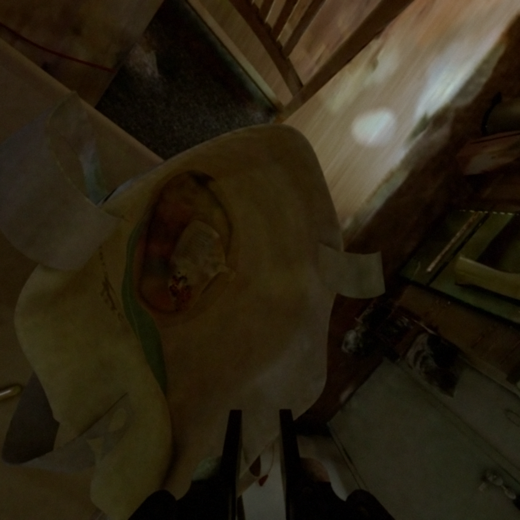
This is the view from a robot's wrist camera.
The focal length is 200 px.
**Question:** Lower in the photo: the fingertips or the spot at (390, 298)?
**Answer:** the fingertips

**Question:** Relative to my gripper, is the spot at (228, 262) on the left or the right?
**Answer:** left

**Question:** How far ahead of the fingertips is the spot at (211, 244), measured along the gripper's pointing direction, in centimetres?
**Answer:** 25.7

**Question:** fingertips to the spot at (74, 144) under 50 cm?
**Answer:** yes

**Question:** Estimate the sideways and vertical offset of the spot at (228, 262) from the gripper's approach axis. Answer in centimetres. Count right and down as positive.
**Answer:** [-7.1, -8.5]

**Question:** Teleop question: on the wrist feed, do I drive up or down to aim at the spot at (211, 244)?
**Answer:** up

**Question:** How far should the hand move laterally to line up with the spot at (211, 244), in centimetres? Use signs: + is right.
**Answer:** -9.3

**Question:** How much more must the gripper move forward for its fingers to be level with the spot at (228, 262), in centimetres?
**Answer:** 32.5

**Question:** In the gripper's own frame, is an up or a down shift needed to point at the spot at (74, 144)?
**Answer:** up

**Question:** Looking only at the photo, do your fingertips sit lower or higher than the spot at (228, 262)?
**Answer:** lower

